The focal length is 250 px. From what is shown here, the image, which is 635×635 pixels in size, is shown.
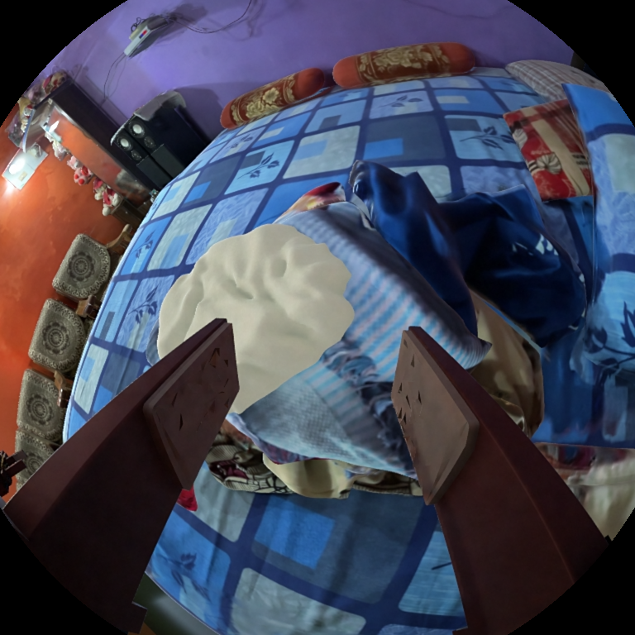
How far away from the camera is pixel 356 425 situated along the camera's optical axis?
188 millimetres

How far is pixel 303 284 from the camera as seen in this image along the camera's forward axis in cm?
16.9

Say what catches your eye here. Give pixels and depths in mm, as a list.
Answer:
- dark blue cloth [500,235]: 255 mm
- orange bolster pillow [358,64]: 655 mm

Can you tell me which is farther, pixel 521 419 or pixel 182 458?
pixel 521 419

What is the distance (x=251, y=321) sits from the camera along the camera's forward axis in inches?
6.85

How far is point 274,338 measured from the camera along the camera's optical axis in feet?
0.55

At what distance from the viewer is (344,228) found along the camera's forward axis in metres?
0.21

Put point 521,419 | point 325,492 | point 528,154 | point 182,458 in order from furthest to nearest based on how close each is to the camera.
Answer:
point 528,154, point 325,492, point 521,419, point 182,458

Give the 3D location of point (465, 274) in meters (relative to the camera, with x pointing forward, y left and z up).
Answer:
(0.259, -0.173, 0.050)

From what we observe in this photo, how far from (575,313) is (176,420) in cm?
37.3

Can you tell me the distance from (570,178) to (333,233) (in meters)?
0.43

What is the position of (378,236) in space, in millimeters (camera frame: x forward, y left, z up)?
(204, -51, 69)

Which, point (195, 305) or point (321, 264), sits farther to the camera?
point (195, 305)

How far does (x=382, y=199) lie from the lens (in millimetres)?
218

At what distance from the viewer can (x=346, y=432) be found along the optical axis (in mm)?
186

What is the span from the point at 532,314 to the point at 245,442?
0.37 meters

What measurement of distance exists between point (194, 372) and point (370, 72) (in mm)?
1178

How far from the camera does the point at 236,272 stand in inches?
7.96
